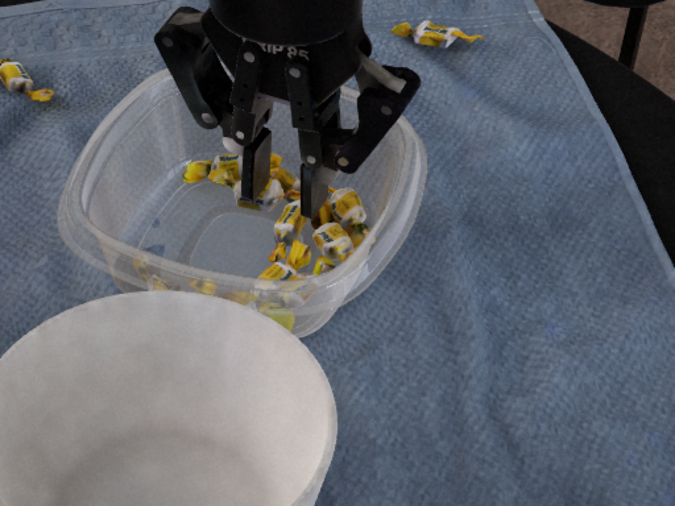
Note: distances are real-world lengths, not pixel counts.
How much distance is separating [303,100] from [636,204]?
225mm

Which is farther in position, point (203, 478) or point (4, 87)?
point (4, 87)

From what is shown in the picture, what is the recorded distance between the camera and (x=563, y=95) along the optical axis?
1075mm

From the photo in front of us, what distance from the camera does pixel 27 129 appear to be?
1.040m

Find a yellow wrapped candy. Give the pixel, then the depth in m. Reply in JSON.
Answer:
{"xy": [293, 219], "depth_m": 0.970}

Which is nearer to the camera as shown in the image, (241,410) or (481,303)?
(241,410)

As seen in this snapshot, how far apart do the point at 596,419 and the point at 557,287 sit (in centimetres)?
9.6

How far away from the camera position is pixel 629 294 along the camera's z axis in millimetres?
955

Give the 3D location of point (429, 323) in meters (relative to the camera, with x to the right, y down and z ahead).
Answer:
(0.048, 0.037, 0.938)

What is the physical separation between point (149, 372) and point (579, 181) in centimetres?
29.4

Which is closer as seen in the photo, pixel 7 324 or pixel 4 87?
pixel 7 324

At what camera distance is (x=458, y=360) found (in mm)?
918

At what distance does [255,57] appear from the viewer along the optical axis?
0.878 m

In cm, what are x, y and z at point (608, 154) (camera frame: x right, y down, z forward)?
(15.5, -5.6, 103.4)

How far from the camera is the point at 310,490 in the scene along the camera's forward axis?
758 millimetres

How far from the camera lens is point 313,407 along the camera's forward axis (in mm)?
812

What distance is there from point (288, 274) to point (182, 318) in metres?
0.110

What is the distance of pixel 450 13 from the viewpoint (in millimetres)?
1134
